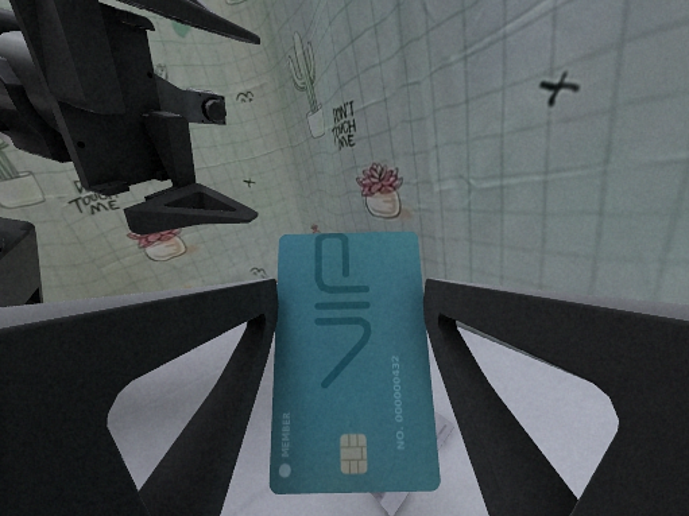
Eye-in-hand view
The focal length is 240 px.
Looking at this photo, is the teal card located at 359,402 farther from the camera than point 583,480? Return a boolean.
False
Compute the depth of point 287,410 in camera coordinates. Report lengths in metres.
Approx. 0.082 metres.
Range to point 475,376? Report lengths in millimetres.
Approx. 64 millimetres.
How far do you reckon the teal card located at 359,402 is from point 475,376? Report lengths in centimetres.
Approx. 3.9 centimetres.
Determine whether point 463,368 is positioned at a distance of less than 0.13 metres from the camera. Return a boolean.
True
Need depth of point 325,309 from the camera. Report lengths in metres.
Approx. 0.089 metres.
